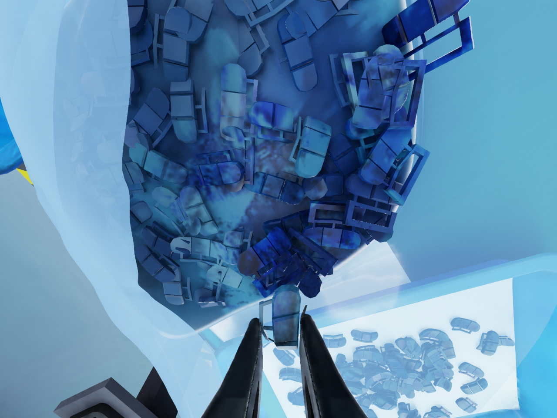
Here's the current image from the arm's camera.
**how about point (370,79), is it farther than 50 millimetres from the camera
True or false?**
True

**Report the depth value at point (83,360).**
Around 1293 millimetres

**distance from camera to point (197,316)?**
Around 146 millimetres

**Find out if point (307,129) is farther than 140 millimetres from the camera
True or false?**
False

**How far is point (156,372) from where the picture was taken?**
Around 407 millimetres

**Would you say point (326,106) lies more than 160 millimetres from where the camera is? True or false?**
False

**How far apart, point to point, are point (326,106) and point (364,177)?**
Around 35 millimetres

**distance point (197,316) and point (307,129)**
Around 128 millimetres

